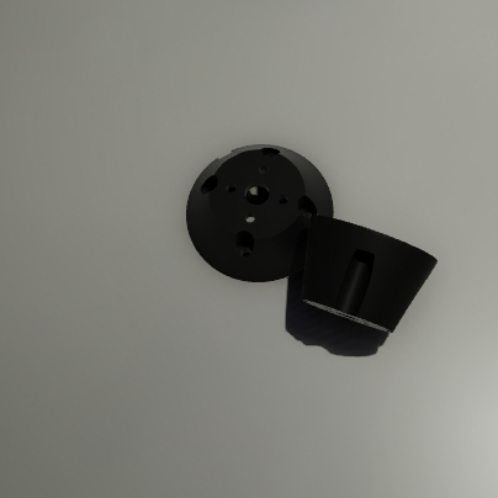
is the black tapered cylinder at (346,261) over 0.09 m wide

No.

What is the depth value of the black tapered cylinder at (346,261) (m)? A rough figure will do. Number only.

0.50

